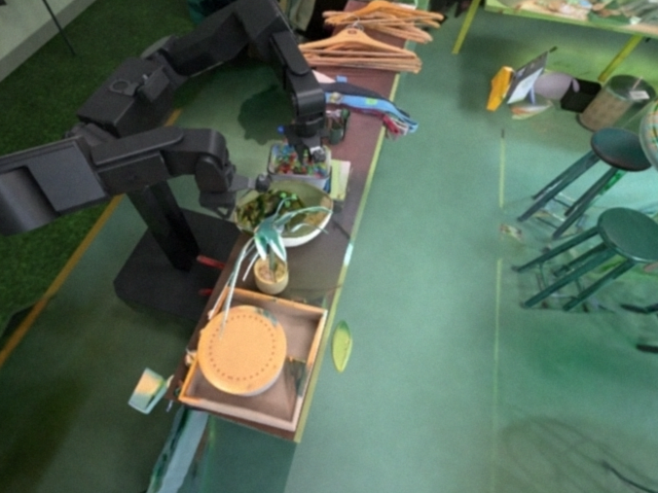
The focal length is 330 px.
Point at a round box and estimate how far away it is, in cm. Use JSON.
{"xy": [250, 330], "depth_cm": 62.6}
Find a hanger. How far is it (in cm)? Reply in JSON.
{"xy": [424, 14], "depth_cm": 134.8}
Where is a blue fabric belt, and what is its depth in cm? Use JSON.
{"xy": [411, 128], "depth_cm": 110.2}
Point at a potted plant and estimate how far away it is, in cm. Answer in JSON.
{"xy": [269, 281], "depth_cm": 74.3}
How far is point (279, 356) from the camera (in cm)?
60.5
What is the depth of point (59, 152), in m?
0.50
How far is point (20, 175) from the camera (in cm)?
49.7
